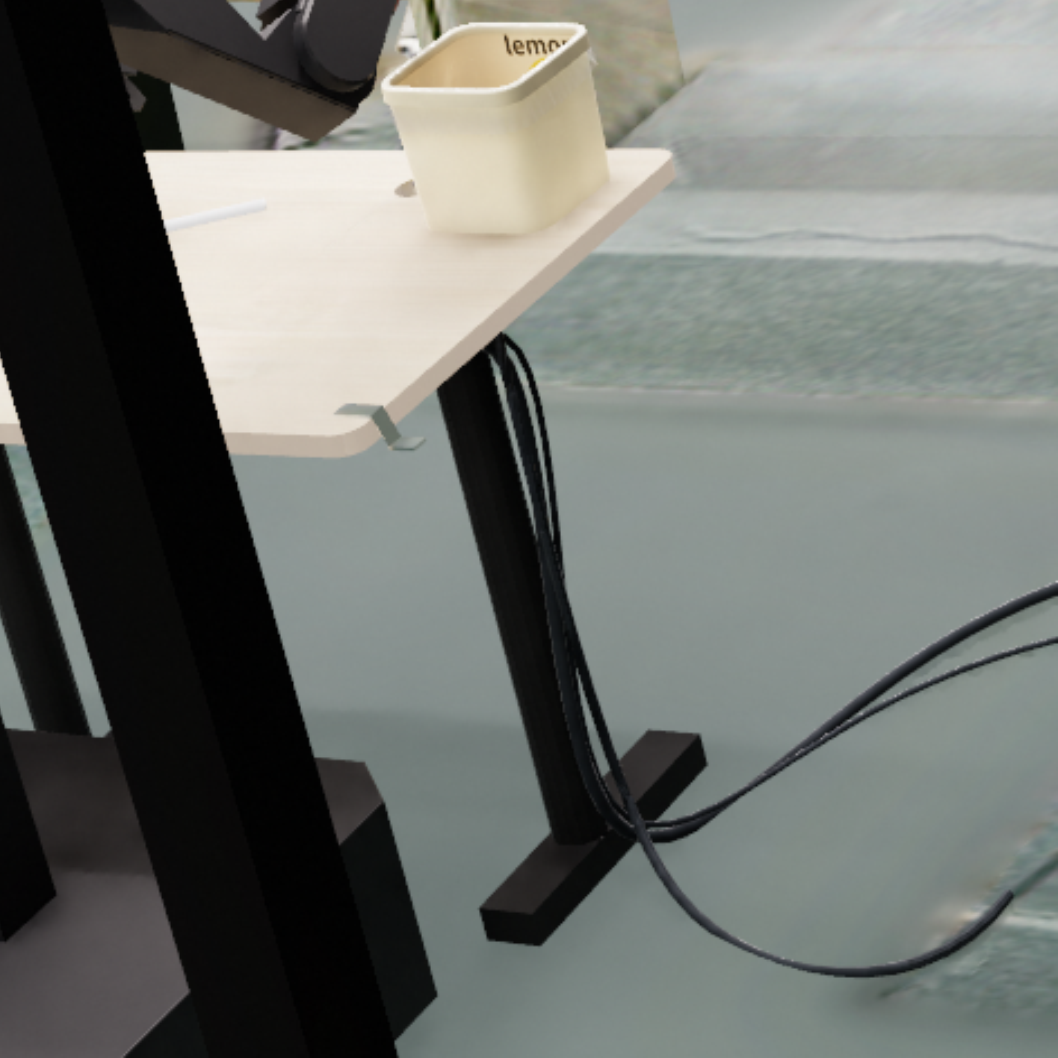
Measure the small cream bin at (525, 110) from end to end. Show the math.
Actual span: about 18.8 cm
Edges: (401, 141), (597, 115)
Span in pixels = sqrt((597 - 401)^2 + (141 - 115)^2) = 198 px
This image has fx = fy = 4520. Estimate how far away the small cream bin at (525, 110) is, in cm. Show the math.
Distance = focal length * actual span / span in pixels = 4520 * 18.8 / 198 = 429.2 cm
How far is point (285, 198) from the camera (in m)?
4.448
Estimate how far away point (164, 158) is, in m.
4.647
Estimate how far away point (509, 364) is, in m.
4.160
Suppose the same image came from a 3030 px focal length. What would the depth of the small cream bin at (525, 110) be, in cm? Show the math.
Distance = focal length * actual span / span in pixels = 3030 * 18.8 / 198 = 287.7 cm
